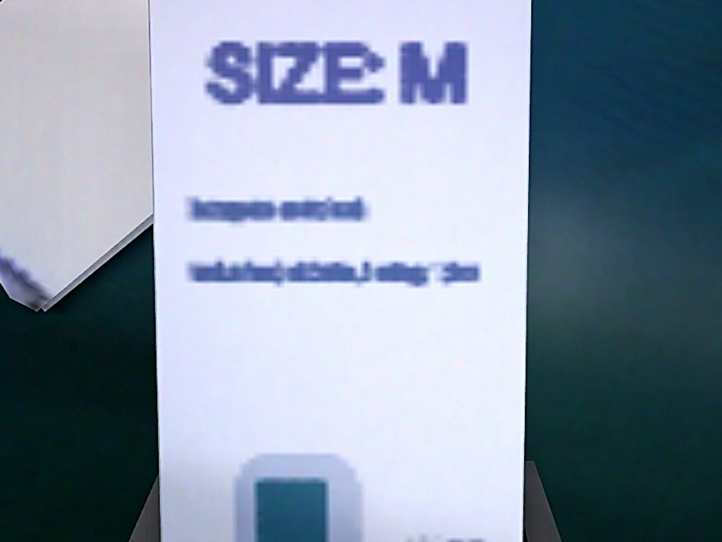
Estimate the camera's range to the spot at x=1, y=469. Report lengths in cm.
25.6cm.
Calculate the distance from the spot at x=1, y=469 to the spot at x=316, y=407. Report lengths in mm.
They're about 190mm apart.
